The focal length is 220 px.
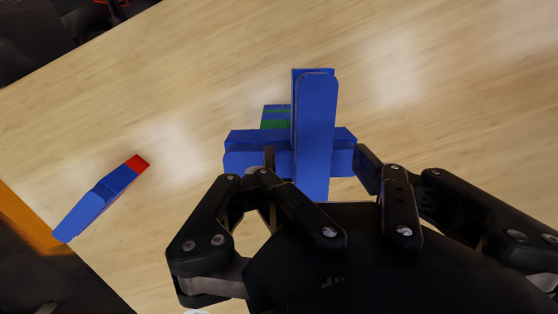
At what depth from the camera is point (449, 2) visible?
315 mm

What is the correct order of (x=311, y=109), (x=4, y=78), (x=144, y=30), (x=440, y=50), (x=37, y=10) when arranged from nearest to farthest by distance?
(x=311, y=109) < (x=144, y=30) < (x=440, y=50) < (x=37, y=10) < (x=4, y=78)

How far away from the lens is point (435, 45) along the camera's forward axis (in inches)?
13.25

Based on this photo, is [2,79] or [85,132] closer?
[85,132]

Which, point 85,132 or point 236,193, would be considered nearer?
point 236,193

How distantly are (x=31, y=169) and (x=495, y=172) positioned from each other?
2.877 feet

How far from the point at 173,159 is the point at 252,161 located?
269mm

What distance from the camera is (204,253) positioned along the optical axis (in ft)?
0.24

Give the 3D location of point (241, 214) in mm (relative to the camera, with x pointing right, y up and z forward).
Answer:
(-22, -33, 126)

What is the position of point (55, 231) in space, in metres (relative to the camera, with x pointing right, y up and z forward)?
(-0.340, -0.113, 0.321)

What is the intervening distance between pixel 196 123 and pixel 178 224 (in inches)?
9.23

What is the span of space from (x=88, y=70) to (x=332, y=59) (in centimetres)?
38.3

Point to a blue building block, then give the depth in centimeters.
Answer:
(319, 109), 16.0 centimeters

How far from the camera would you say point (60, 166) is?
15.80 inches

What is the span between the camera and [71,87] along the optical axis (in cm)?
34.3

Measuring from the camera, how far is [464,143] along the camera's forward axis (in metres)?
0.41

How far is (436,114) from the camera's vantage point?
381mm

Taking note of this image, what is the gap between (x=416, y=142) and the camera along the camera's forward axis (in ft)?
1.32

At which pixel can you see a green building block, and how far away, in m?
[271, 123], 0.262 m
